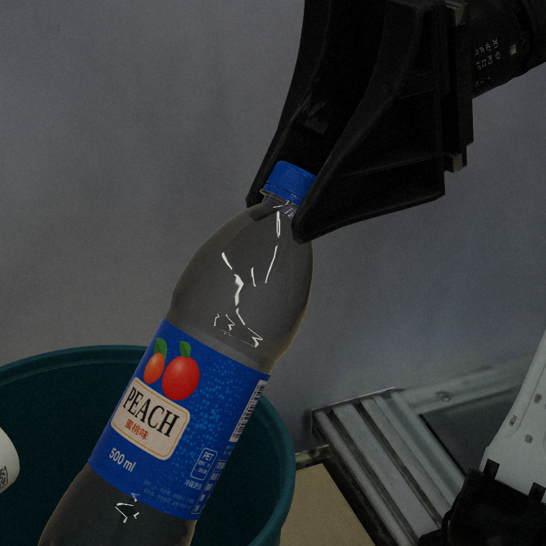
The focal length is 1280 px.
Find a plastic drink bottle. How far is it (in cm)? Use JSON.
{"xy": [264, 298], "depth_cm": 57.9}
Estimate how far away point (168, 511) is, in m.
0.576
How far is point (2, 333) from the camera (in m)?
1.047
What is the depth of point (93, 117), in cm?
98.4
